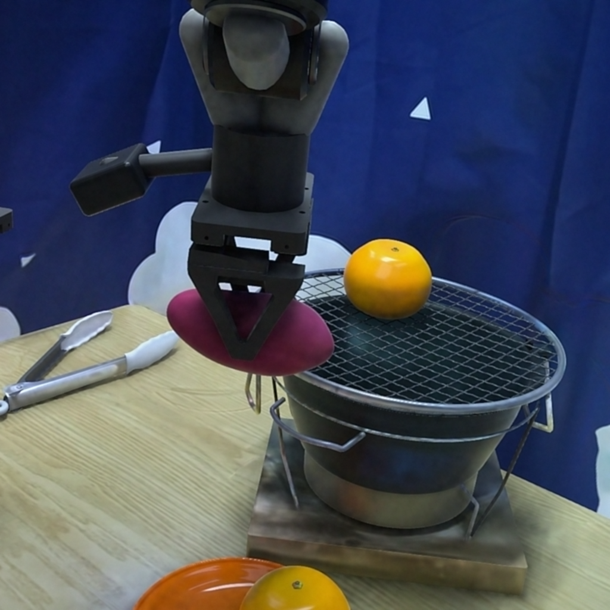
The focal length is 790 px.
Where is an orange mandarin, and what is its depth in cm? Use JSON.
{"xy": [379, 291], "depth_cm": 65.2}
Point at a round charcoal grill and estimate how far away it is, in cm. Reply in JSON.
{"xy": [420, 474], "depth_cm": 59.9}
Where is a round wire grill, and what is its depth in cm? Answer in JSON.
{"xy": [526, 397], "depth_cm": 56.0}
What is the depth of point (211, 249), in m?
0.45
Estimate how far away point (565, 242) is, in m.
0.73
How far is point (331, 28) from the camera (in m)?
0.40
